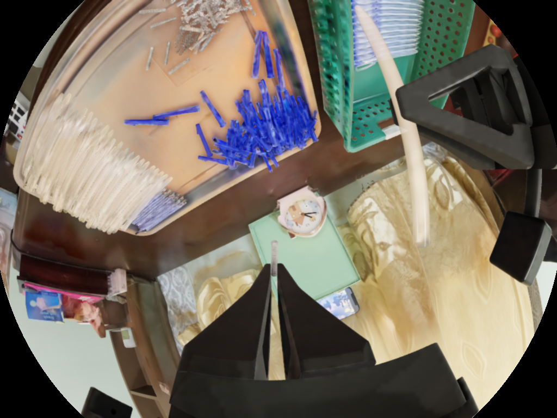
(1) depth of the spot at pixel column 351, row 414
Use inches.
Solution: 0.9
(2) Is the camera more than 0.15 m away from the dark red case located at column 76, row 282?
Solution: yes
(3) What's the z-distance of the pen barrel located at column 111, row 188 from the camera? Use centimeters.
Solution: 19.1
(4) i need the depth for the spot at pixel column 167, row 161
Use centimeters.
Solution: 23.8
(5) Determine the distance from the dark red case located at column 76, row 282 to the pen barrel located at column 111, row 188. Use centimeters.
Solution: 46.0
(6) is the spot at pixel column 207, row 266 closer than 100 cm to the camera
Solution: yes
